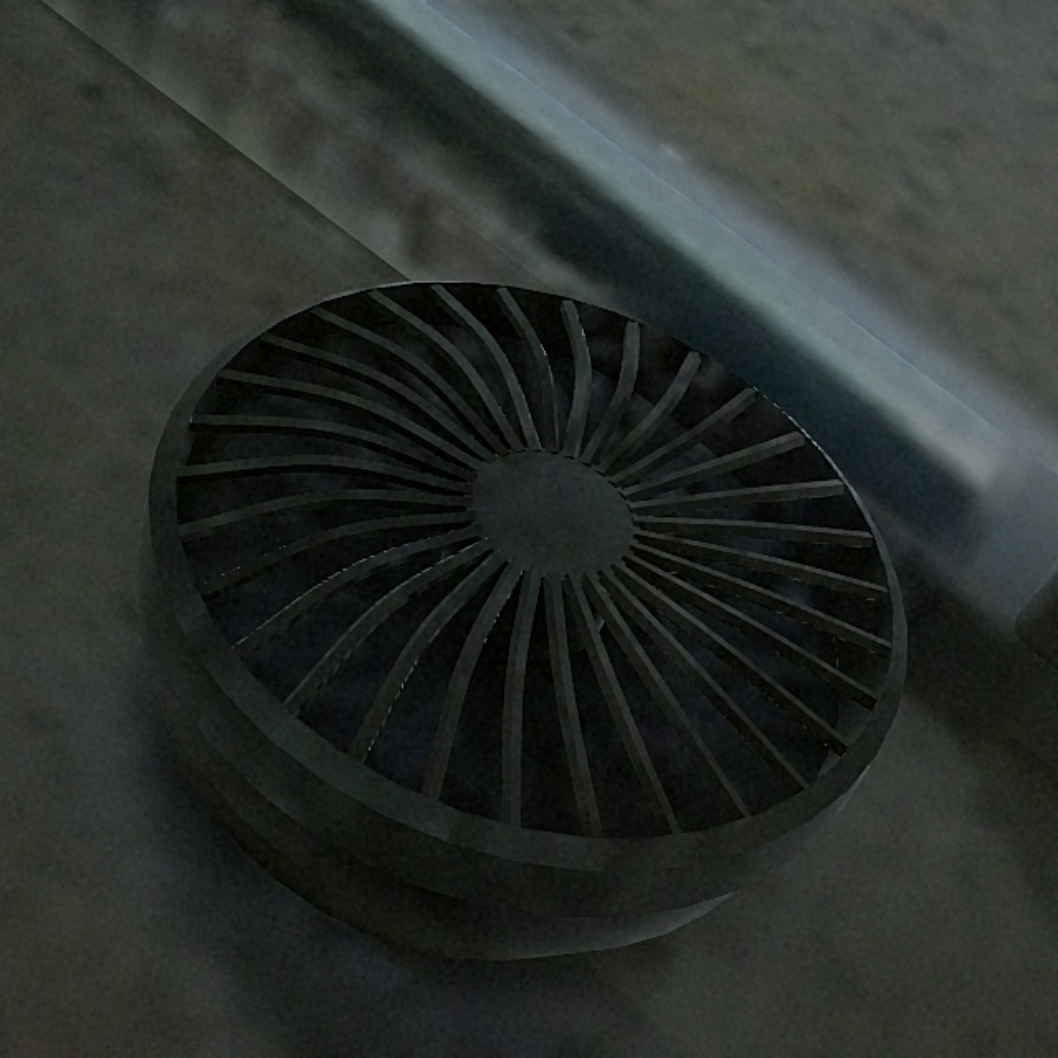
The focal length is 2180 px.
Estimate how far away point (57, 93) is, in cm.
55.1
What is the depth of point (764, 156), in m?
0.651
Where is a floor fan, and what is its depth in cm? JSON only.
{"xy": [609, 700], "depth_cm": 40.6}
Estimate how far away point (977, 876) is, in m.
0.510
